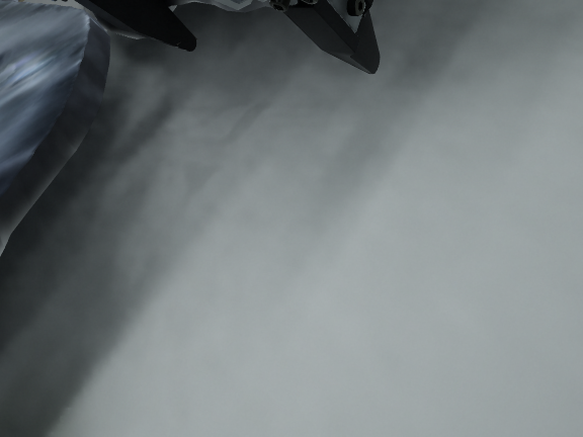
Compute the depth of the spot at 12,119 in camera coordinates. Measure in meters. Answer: About 0.207m
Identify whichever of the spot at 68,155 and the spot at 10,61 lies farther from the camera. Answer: The spot at 10,61
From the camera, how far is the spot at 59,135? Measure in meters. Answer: About 0.186m
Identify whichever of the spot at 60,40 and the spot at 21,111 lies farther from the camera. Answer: The spot at 60,40
